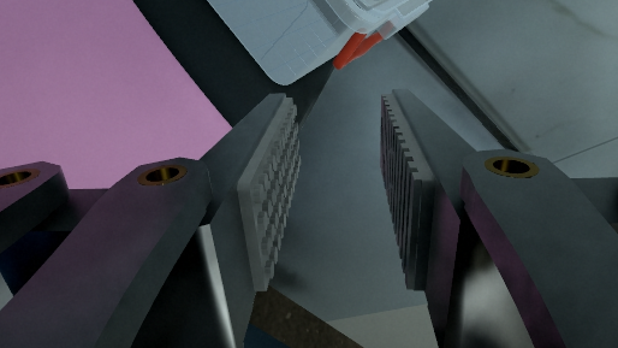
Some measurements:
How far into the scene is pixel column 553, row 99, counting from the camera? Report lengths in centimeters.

It's 43.6 cm away.

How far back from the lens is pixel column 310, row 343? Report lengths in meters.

That's 1.150 m.

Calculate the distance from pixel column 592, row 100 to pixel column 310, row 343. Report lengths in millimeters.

Estimated: 1008 mm.

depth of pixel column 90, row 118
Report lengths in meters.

Close to 0.177 m.

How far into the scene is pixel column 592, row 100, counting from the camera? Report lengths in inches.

The camera is 16.6 in from pixel column 592, row 100.

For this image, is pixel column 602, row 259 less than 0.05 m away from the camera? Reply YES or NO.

YES

